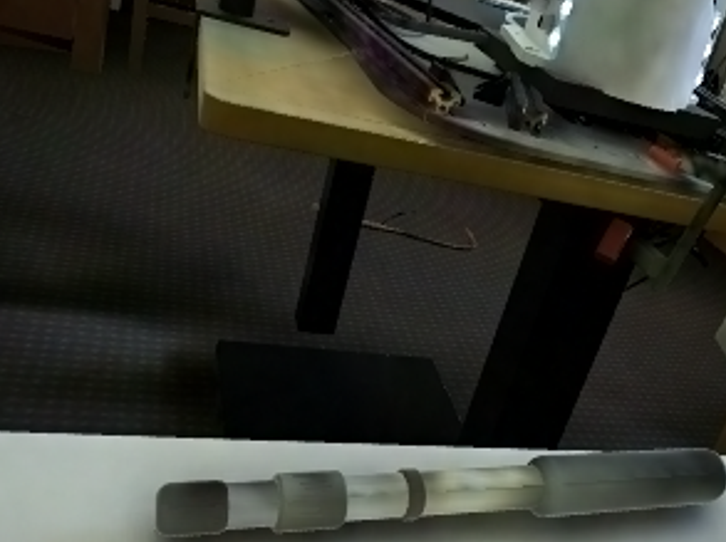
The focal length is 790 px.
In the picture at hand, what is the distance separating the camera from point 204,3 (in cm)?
75.8

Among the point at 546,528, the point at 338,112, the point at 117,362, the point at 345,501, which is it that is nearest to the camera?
the point at 345,501

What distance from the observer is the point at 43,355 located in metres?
1.48

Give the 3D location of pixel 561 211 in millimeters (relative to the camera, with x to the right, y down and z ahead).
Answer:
(179, -53, 699)

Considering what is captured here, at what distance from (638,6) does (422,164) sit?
0.770 feet

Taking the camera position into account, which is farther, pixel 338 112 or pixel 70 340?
pixel 70 340

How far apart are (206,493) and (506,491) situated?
66 mm

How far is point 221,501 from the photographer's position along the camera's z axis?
157 millimetres

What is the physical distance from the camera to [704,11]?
0.65 metres

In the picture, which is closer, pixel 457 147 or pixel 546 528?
pixel 546 528

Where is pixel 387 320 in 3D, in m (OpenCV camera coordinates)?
(0.065, 0.118, 1.880)

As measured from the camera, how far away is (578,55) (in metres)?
0.66

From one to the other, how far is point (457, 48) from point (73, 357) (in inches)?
37.83

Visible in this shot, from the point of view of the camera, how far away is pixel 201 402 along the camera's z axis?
1.45 m

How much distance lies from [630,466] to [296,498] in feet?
0.27

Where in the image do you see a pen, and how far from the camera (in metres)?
(246, 503), 0.159 metres

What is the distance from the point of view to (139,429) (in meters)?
1.35

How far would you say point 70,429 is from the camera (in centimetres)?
132.2
